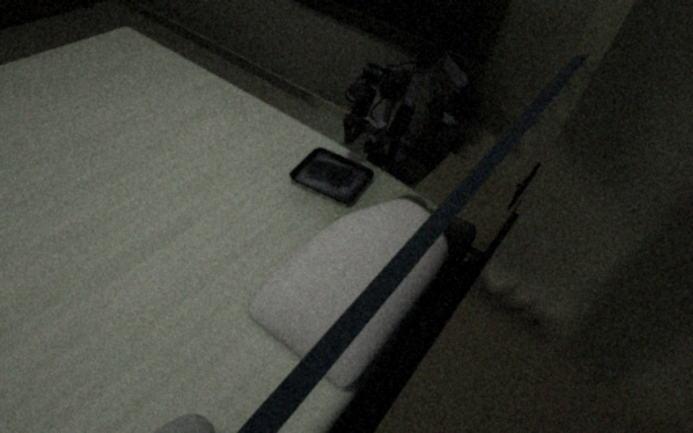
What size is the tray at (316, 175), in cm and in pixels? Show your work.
Actual size ≈ 24.7 cm
Opposite edges: (302, 161), (362, 189)
Size in the image = √((362 − 302)² + (189 − 161)²) = 66 px
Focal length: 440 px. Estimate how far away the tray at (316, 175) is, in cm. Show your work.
Distance = focal length × actual size ÷ size in the image = 440 × 24.7 ÷ 66 = 164.7 cm
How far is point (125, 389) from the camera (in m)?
1.010
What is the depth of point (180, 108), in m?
1.762
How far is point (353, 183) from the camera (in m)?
1.570
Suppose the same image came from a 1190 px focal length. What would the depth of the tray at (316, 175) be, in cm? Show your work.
Distance = focal length × actual size ÷ size in the image = 1190 × 24.7 ÷ 66 = 445.3 cm
